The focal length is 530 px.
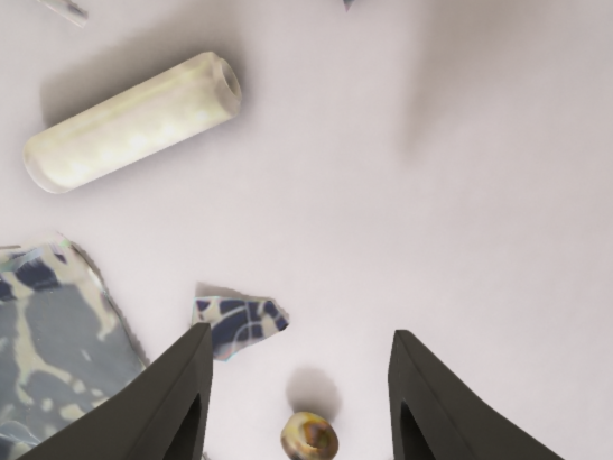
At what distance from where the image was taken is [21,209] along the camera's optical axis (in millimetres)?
156

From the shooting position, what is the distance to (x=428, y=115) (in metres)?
0.13

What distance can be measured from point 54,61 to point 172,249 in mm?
59

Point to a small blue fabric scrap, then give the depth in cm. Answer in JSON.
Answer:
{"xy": [235, 334], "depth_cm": 16.2}

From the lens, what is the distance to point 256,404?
6.87 inches

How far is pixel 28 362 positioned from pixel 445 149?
0.487ft

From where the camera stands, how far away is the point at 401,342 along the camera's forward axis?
105mm

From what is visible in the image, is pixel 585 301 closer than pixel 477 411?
No

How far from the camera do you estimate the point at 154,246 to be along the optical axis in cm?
15.6

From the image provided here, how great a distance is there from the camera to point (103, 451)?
63mm

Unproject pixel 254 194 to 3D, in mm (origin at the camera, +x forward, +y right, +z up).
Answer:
(145, -14, 10)

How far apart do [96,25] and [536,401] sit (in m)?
0.16

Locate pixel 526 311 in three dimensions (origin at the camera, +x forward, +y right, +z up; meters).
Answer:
(0.149, 0.062, -0.023)

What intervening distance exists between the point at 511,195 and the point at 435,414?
0.244 ft

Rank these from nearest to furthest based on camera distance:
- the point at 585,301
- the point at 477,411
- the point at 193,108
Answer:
1. the point at 477,411
2. the point at 193,108
3. the point at 585,301

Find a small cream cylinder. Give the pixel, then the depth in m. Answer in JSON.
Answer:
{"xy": [179, 97], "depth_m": 0.121}

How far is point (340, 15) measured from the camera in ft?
0.41

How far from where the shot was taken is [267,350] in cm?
16.5

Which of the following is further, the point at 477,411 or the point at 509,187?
the point at 509,187

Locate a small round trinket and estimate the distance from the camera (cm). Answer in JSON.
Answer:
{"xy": [309, 429], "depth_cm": 16.8}
